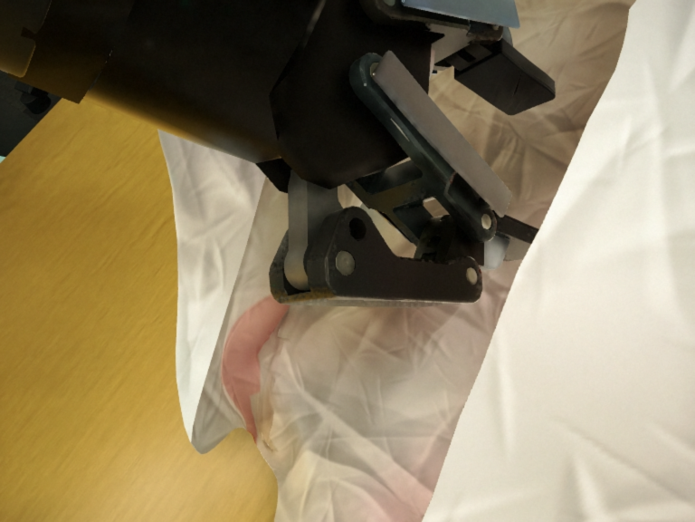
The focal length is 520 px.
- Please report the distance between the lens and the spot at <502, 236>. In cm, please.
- It's about 17 cm away.
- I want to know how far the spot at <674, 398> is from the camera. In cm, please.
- Approximately 9 cm.
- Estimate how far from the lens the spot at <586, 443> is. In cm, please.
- It's 8 cm away.
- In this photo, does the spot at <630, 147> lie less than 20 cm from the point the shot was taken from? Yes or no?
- yes
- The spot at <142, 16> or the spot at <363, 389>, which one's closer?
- The spot at <142, 16> is nearer.
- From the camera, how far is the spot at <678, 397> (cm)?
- 9 cm, roughly.
